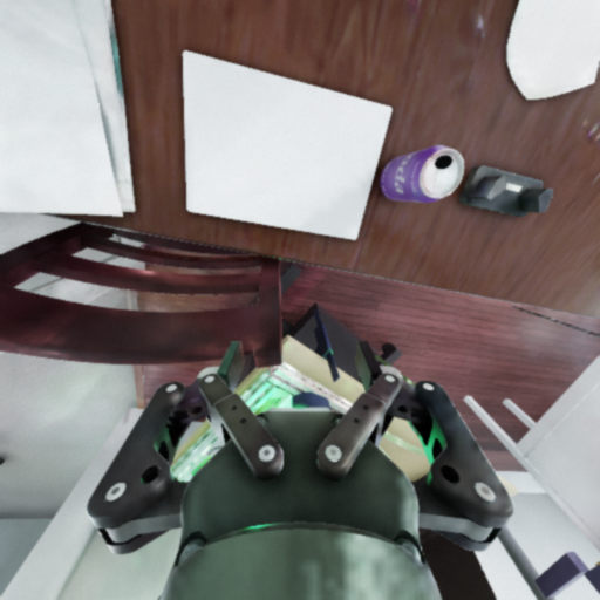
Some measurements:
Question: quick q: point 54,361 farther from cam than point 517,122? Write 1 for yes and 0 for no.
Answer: 1

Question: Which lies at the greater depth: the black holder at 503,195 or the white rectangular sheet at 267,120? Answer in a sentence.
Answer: Out of the black holder at 503,195 and the white rectangular sheet at 267,120, the one further from the camera is the black holder.

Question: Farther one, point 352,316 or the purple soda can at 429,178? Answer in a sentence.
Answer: Between the purple soda can at 429,178 and point 352,316, the one that lies farther from the camera is point 352,316.

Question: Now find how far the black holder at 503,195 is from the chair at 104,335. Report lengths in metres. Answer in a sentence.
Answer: Between the chair at 104,335 and the black holder at 503,195, the distance is 0.670 metres.

